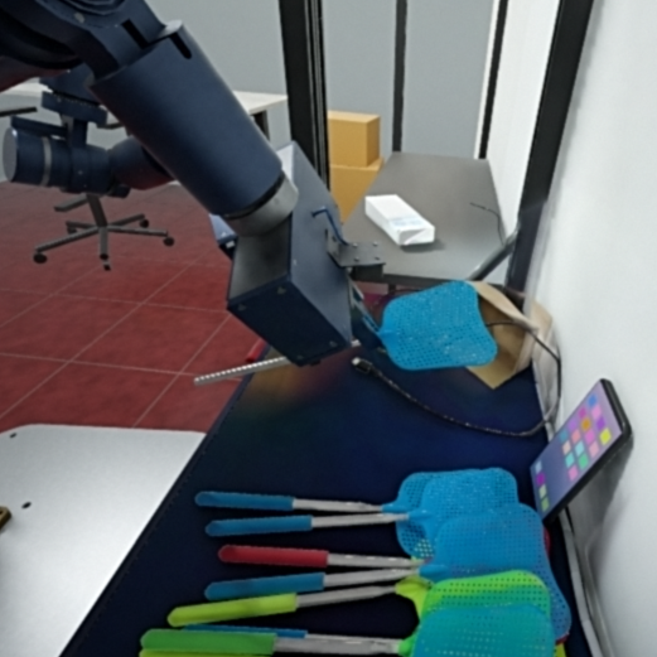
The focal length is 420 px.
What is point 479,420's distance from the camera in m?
0.504

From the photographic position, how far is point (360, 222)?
1.066 meters

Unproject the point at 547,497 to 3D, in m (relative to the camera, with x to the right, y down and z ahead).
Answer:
(0.218, 0.163, 0.380)

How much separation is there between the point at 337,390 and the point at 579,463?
1.020ft

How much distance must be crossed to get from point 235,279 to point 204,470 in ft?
0.961

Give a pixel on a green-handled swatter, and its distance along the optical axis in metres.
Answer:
(325, 646), 0.323 metres

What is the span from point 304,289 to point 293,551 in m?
0.256

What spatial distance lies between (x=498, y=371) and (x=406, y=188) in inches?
35.15

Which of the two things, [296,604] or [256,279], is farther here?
[296,604]

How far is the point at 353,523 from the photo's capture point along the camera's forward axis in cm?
40.7

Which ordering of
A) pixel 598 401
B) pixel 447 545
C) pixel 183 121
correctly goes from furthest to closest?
pixel 447 545, pixel 598 401, pixel 183 121

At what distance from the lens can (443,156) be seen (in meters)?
1.658

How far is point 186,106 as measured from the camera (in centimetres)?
22.5

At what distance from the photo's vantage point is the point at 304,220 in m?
0.295

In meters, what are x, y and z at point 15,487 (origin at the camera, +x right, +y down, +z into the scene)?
(-0.503, 0.264, 0.885)

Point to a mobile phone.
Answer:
(604, 431)

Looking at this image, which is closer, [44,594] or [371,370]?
[371,370]

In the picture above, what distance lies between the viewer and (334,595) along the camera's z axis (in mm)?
361

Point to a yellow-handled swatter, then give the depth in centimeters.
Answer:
(178, 618), 36.8 centimeters

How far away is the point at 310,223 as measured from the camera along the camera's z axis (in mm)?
304
